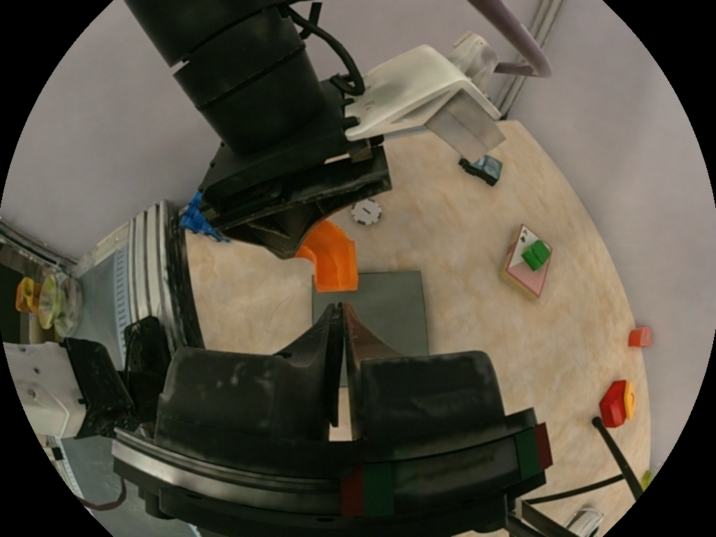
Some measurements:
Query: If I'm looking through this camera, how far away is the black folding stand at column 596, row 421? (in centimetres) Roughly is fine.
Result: 21 centimetres
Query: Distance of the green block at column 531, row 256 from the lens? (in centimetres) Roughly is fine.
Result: 27 centimetres
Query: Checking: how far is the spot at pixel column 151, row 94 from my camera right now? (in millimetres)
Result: 174 millimetres
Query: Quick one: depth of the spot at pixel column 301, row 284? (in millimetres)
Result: 290 millimetres
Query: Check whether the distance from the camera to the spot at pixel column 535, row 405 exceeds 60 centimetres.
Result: No
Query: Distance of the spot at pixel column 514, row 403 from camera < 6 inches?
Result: No
